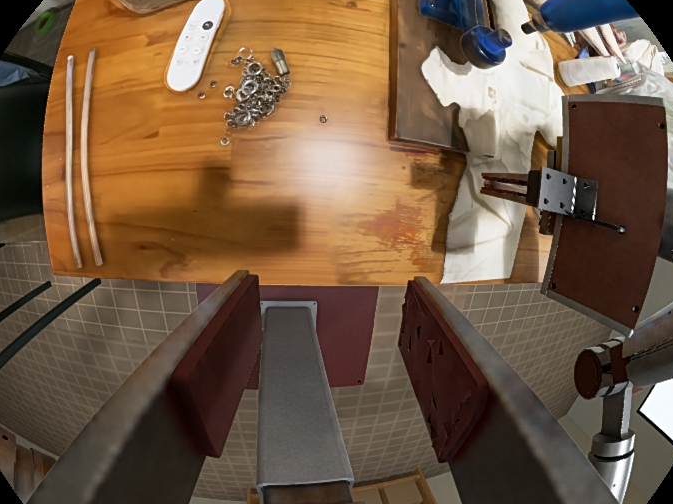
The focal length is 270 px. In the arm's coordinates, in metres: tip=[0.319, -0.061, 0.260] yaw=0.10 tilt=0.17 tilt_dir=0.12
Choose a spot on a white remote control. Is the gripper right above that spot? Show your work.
White remote control: at (190, 57)
Going straight down, the gripper lands at: (296, 212)
Gap right in the picture: about -0.117 m
Gap up in the picture: about 0.169 m
Picture right, in the arm's axes = (cos(yaw), sin(yaw)) = (cos(0.10), sin(0.10)) = (0.995, 0.100)
Picture up, in the arm's axes = (-sin(yaw), cos(yaw)) = (-0.100, 0.995)
Move = gap right * picture right + gap up * picture up = -0.117 * (0.995, 0.100) + 0.169 * (-0.100, 0.995) = (-0.133, 0.156) m
New position = tip + move = (0.319, -0.061) + (-0.133, 0.156) = (0.186, 0.095) m
Length of the move = sqrt((-0.133)^2 + 0.156^2) = 0.205 m
Lined up (within 0.02 m)? 0.205 >= 0.02, so no
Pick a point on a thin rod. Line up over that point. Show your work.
Thin rod: at (79, 263)
Going straight down, the gripper lands at: (296, 212)
Gap right in the picture: about -0.287 m
Gap up in the picture: about -0.049 m
Picture right, in the arm's axes = (cos(yaw), sin(yaw)) = (cos(0.10), sin(0.10)) = (0.995, 0.100)
Picture up, in the arm's axes = (-sin(yaw), cos(yaw)) = (-0.100, 0.995)
Move = gap right * picture right + gap up * picture up = -0.287 * (0.995, 0.100) + (-0.049) * (-0.100, 0.995) = (-0.281, -0.077) m
New position = tip + move = (0.319, -0.061) + (-0.281, -0.077) = (0.038, -0.138) m
Length of the move = sqrt((-0.281)^2 + (-0.077)^2) = 0.291 m
Lined up before moving (within 0.02 m)? 0.291 >= 0.02, so no
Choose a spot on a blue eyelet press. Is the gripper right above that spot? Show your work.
Blue eyelet press: at (458, 3)
Going straight down, the gripper lands at: (296, 212)
Gap right in the picture: about 0.163 m
Gap up in the picture: about 0.265 m
Picture right, in the arm's axes = (cos(yaw), sin(yaw)) = (cos(0.10), sin(0.10)) = (0.995, 0.100)
Picture up, in the arm's axes = (-sin(yaw), cos(yaw)) = (-0.100, 0.995)
Move = gap right * picture right + gap up * picture up = 0.163 * (0.995, 0.100) + 0.265 * (-0.100, 0.995) = (0.136, 0.280) m
New position = tip + move = (0.319, -0.061) + (0.136, 0.280) = (0.455, 0.219) m
Length of the move = sqrt(0.136^2 + 0.280^2) = 0.311 m
Lined up (within 0.02 m)? 0.311 >= 0.02, so no
